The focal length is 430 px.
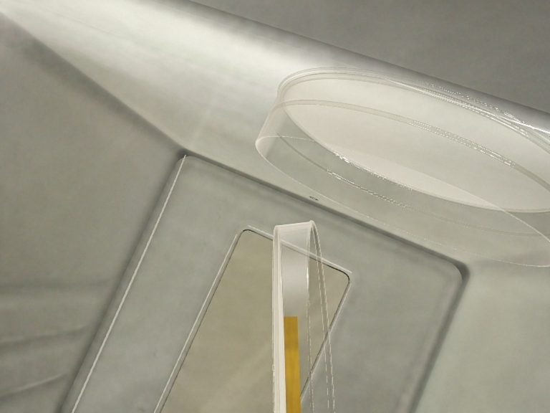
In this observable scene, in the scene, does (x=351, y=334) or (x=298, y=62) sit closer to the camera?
(x=298, y=62)

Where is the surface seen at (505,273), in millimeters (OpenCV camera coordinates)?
(131, 38, 245)

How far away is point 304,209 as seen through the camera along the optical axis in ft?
1.188

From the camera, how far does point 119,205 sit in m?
0.339

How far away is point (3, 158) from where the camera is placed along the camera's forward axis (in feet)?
0.742

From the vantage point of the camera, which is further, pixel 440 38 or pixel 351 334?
pixel 351 334

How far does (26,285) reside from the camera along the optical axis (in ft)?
0.933

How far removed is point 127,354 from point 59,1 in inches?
12.13

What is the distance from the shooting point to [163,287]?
377 millimetres

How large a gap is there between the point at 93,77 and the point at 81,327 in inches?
8.55

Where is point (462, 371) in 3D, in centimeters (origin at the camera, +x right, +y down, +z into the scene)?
(10.9, 9.5, 24.9)

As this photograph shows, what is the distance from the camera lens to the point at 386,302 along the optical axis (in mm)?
340

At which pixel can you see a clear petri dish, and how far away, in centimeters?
(439, 195), 16.3 centimeters

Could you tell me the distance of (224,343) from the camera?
1.173 feet

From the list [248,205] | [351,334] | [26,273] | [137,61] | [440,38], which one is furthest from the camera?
[248,205]

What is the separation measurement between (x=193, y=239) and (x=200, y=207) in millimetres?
29

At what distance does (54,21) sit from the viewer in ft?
0.543
